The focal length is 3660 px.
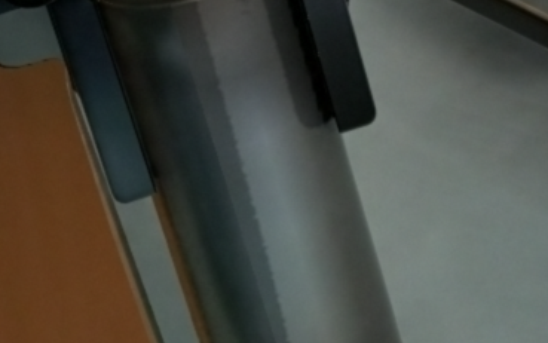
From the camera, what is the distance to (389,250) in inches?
26.80

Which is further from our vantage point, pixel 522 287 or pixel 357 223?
pixel 522 287

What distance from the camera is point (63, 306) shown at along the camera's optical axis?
2.12 metres

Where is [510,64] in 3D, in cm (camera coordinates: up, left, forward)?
(2.1, -4.7, 72.9)

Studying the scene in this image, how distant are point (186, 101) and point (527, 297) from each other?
117 millimetres

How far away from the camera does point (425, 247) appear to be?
67.8cm

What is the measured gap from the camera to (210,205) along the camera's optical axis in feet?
1.87

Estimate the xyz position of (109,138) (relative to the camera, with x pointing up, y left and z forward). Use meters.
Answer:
(0.005, 0.025, 0.560)

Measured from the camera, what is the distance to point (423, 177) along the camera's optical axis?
0.70 metres

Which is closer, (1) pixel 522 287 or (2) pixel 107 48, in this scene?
(2) pixel 107 48

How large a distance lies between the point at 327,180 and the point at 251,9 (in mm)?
35

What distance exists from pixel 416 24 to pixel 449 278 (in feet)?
0.32

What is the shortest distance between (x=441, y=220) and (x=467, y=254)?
0.047ft

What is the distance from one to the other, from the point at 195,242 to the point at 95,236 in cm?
160.9

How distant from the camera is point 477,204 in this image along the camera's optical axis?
2.254 ft

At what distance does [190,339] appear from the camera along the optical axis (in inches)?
26.42

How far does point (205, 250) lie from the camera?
22.68 inches

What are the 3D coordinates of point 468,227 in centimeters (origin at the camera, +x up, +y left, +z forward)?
(-1.1, -3.6, 68.1)

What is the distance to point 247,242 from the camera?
22.55 inches

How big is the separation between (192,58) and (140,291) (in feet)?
0.46
